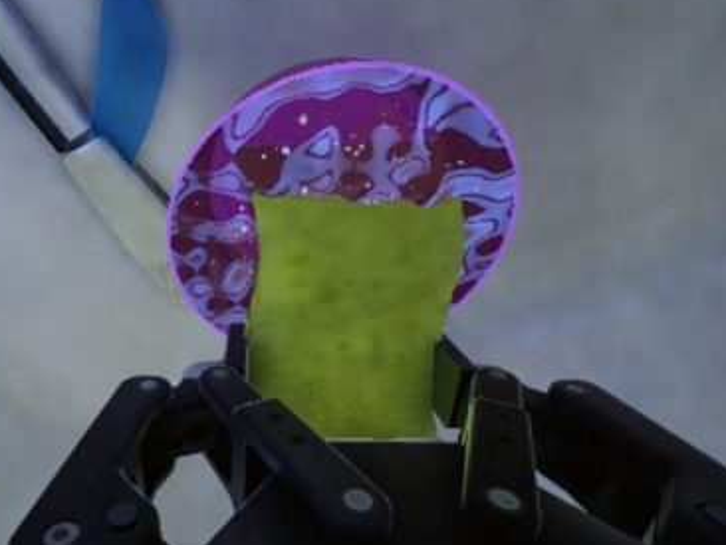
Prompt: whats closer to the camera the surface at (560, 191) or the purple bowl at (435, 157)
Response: The purple bowl at (435, 157)

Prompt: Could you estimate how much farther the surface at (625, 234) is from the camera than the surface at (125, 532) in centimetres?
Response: 19.6 cm

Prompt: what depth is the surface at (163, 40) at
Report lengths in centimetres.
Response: 14.9 cm

